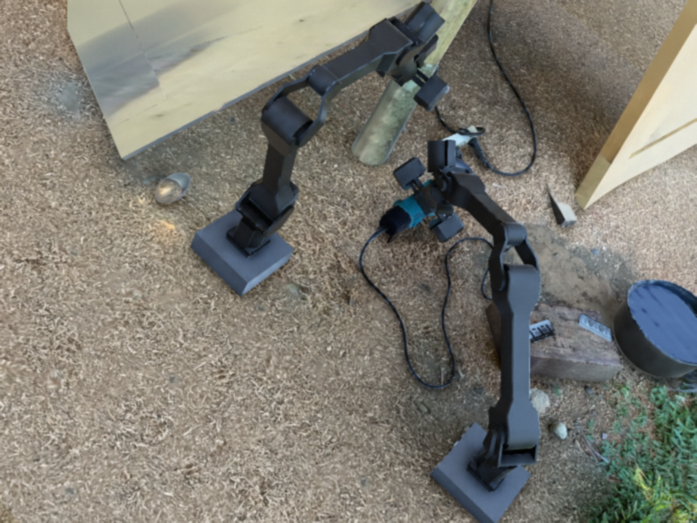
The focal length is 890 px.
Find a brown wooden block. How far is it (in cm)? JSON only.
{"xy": [574, 342], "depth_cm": 184.9}
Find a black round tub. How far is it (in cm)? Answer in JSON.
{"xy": [659, 331], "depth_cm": 195.9}
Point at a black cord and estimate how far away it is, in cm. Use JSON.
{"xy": [424, 383], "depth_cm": 170.8}
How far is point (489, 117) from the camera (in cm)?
224.7
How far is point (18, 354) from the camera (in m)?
1.436
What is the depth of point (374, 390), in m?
1.663
